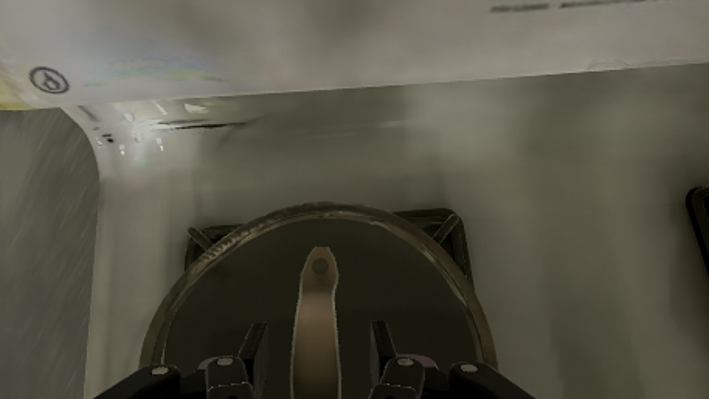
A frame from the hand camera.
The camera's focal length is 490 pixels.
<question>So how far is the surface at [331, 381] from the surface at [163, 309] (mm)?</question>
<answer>93</answer>
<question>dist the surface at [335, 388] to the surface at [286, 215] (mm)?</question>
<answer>93</answer>
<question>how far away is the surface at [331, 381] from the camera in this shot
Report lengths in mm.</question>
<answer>187</answer>
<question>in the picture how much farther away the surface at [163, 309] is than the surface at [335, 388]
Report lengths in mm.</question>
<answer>41</answer>
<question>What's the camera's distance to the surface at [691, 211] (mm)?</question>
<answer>404</answer>
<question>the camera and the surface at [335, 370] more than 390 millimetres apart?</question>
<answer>no</answer>
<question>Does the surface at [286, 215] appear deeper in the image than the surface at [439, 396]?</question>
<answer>yes</answer>
